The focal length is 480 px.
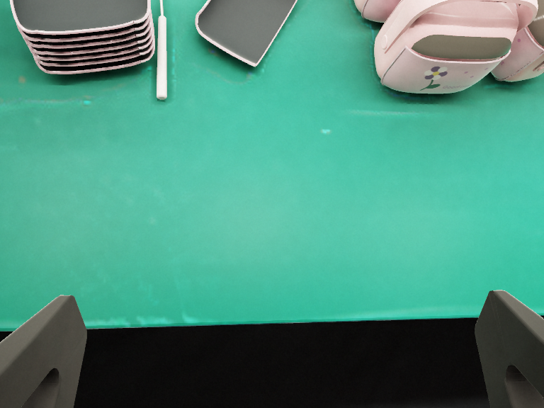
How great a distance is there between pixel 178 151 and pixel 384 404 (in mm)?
925

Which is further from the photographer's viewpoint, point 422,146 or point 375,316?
point 422,146

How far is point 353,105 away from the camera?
46.4cm

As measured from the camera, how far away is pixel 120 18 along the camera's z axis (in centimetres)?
38.3

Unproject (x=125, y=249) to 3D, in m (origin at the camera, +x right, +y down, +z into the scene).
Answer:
(-0.120, 0.037, 0.396)

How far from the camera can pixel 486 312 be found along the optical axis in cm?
10.4

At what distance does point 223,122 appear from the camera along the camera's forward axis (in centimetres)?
43.7

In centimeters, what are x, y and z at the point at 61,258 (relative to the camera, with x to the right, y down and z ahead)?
(-16.8, 4.4, 38.5)

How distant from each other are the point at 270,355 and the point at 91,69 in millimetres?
834

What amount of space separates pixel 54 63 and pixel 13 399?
1.210 feet

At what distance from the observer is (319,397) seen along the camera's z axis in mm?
1093

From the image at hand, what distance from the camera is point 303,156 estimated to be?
1.453 ft

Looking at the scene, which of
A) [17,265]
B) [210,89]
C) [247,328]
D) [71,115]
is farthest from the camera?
[247,328]

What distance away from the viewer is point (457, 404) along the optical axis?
3.758 feet

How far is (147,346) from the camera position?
1055 mm

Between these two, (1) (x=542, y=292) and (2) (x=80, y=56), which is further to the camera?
(1) (x=542, y=292)

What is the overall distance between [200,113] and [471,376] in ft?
3.41

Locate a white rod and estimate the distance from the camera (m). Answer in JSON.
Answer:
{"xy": [161, 91], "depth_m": 0.423}
